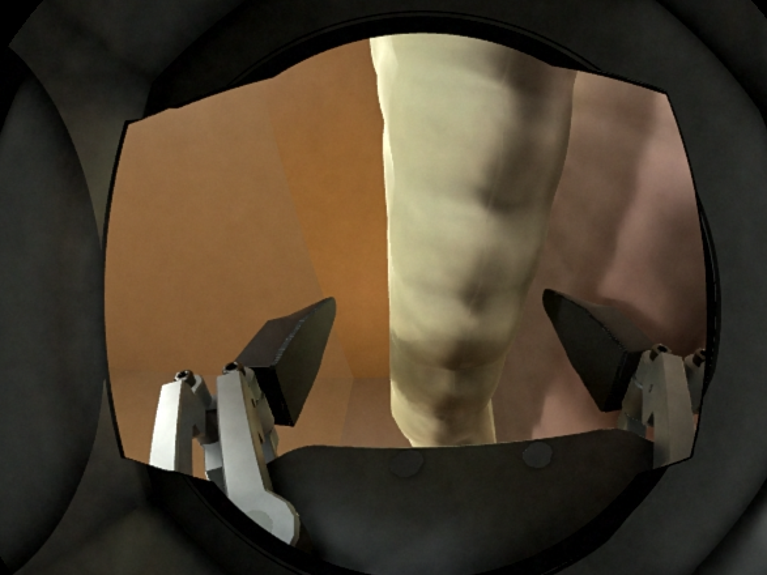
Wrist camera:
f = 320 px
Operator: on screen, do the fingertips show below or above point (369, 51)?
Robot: below
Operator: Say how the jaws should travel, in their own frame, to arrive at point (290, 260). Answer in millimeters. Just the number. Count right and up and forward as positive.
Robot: [-150, -47, 203]
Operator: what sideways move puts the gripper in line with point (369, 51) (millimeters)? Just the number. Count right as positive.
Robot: -50
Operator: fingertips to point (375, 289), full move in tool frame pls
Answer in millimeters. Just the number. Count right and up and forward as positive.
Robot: [-55, -83, 210]
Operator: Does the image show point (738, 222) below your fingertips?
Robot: no
